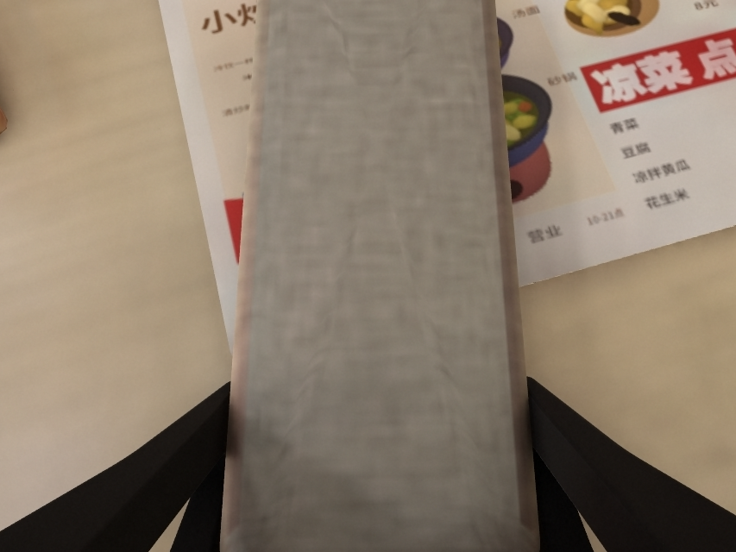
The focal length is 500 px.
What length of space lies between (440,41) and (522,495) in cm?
9.7

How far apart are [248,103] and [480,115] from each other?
0.101 m

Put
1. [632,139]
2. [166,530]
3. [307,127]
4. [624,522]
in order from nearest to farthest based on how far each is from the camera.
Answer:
[624,522] < [307,127] < [166,530] < [632,139]

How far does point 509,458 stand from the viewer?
0.299 ft

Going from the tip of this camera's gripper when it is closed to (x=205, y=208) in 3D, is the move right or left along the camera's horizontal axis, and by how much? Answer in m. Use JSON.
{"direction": "left", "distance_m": 0.057}

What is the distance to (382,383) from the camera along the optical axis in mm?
96

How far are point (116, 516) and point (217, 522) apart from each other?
36mm

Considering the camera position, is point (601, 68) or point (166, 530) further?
point (601, 68)

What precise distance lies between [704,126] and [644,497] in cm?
16.1

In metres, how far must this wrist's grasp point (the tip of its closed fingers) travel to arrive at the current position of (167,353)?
0.081

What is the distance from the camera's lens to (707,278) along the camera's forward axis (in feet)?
0.525

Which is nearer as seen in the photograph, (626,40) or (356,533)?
(356,533)

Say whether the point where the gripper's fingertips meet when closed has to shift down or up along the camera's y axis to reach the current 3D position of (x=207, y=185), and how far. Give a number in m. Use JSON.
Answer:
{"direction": "up", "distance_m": 0.058}

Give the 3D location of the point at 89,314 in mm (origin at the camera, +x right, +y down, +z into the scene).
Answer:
(-88, 12, 164)

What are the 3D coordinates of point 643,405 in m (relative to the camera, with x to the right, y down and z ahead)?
(0.084, 0.039, 0.150)

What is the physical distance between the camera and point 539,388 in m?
0.098

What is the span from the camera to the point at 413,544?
0.088 meters

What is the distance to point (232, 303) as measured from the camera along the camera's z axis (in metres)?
0.161

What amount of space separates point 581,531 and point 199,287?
0.127 meters

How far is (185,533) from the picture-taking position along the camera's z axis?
93 millimetres

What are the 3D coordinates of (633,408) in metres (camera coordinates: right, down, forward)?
(0.081, 0.040, 0.150)

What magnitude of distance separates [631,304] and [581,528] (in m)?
0.090

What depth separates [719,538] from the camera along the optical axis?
0.176 feet

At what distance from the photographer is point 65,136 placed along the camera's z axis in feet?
0.593

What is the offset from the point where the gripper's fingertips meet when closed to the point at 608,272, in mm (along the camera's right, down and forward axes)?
(76, -29, 51)

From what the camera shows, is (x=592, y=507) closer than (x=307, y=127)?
Yes

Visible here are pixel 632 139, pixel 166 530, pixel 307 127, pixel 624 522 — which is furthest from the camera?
pixel 632 139
